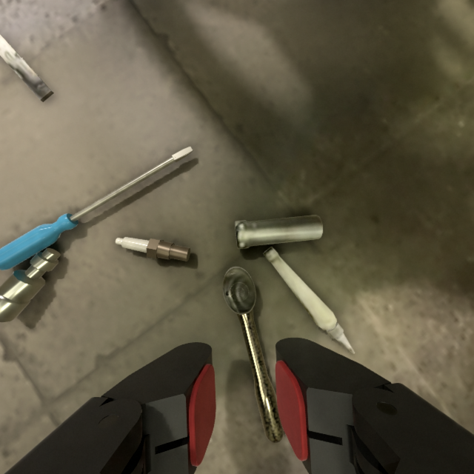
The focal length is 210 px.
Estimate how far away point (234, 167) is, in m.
0.21
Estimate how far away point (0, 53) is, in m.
0.21
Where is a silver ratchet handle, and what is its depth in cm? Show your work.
Pixel: (232, 292)
Opposite edges: (233, 266), (277, 442)
Apparent size = √((277 − 233)² + (442 − 266)²) = 181 px
Actual size ≈ 15.6 cm
Depth = focal length × actual size / apparent size = 210 × 15.6 / 181 = 18.1 cm
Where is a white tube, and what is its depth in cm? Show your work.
Pixel: (316, 304)
Opposite edges: (265, 251), (354, 352)
Apparent size = √((354 − 265)² + (352 − 251)²) = 135 px
Actual size ≈ 12.3 cm
Depth = focal length × actual size / apparent size = 210 × 12.3 / 135 = 19.1 cm
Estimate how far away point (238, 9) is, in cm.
21.9
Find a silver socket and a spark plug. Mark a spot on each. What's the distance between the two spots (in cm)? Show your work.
Silver socket: at (275, 233), depth ≈ 18.3 cm
Spark plug: at (173, 250), depth ≈ 18.9 cm
Gap in the image plane ≈ 9.2 cm
Depth gap = 18.9 − 18.3 = 0.6 cm
Straight-line distance = √(gap in the image plane² + depth gap²) = √(9.2² + 0.6²) = 9.2 cm
